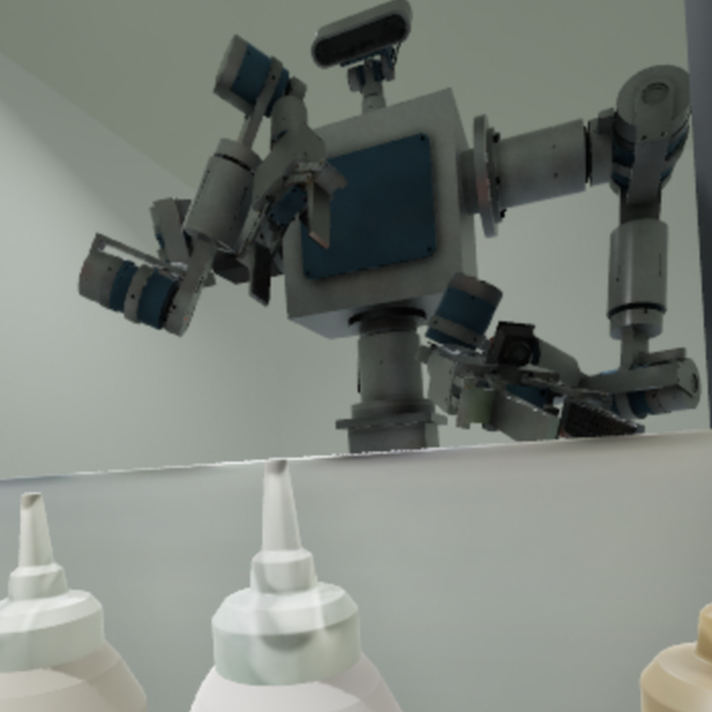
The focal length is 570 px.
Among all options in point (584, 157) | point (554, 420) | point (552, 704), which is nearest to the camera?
point (552, 704)

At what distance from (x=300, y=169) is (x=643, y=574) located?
557 mm

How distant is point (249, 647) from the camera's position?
10.6 centimetres

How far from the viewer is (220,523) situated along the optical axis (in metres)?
0.177

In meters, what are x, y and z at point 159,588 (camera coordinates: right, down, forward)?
(-0.068, 0.081, 0.181)

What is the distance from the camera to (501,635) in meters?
0.144

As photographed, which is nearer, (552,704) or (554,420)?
(552,704)

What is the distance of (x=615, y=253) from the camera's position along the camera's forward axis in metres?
0.854

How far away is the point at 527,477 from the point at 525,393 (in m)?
0.276

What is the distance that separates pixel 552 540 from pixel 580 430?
21.9cm

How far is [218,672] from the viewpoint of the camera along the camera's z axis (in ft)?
0.367

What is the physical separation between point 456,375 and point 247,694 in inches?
13.74

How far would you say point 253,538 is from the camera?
0.173 metres

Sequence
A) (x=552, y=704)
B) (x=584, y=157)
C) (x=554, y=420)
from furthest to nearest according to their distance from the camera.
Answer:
(x=584, y=157) > (x=554, y=420) > (x=552, y=704)

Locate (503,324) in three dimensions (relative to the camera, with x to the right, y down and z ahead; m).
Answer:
(0.107, -0.018, 0.435)

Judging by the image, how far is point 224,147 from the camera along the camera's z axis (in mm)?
771

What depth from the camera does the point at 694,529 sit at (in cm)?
13.5

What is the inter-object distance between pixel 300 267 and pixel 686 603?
2.666 ft

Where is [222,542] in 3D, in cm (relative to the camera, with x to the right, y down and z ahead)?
(-4.4, 6.2, 17.6)

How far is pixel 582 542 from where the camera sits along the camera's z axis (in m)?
0.143

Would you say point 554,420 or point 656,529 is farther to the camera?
point 554,420

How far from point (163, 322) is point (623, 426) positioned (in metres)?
0.608
